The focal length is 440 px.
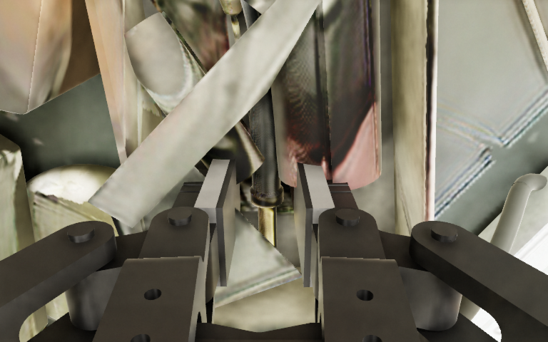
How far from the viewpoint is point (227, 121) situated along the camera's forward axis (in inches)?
4.46

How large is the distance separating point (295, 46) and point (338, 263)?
63 mm

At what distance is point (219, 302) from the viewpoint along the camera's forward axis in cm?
13.6

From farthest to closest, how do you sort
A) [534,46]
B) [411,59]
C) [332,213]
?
[534,46], [411,59], [332,213]

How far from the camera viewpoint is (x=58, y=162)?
17.6 cm

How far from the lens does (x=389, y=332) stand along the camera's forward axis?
0.187 feet

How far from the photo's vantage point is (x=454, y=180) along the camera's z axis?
177 mm

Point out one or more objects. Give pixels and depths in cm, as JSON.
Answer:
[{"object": "thin straight stick", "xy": [537, 27], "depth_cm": 15.0}]

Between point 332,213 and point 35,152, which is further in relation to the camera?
point 35,152

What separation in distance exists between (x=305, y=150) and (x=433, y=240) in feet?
0.153

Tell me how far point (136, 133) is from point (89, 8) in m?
0.034

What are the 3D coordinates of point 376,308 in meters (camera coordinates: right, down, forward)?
(0.014, 0.019, 0.061)

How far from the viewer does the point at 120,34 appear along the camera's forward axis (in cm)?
11.2

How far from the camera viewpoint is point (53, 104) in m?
0.167

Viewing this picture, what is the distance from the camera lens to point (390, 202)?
0.505ft

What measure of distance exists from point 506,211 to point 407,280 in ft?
0.249

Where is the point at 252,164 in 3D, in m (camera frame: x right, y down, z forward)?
(-0.006, -0.002, 0.129)

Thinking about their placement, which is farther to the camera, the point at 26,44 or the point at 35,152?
the point at 35,152
